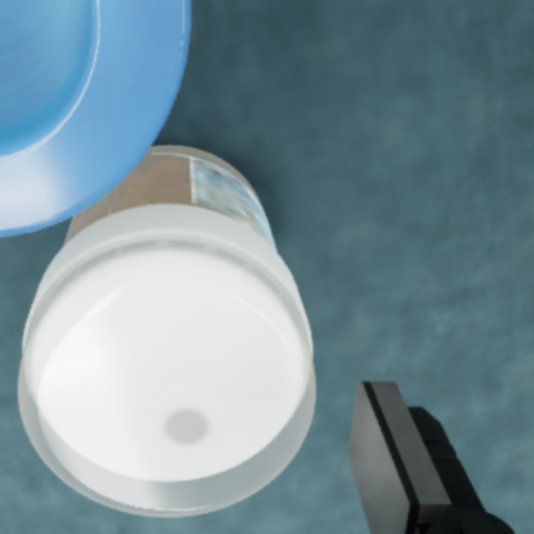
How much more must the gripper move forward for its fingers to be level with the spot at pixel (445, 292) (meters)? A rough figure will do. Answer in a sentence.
Counting only the direction the gripper points, the spot at pixel (445, 292) is ahead of the jaw tips by 0.10 m.

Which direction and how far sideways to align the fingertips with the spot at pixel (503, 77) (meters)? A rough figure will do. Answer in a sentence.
In the left-right direction, the spot at pixel (503, 77) is displaced from the claw by 0.11 m to the right.

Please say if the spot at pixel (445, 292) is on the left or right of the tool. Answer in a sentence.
Relative to the gripper, the spot at pixel (445, 292) is on the right.

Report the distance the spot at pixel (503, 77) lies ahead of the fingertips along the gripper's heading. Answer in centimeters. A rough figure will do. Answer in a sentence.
Looking down the gripper's axis, the fingertips are behind the spot at pixel (503, 77) by 10 cm.

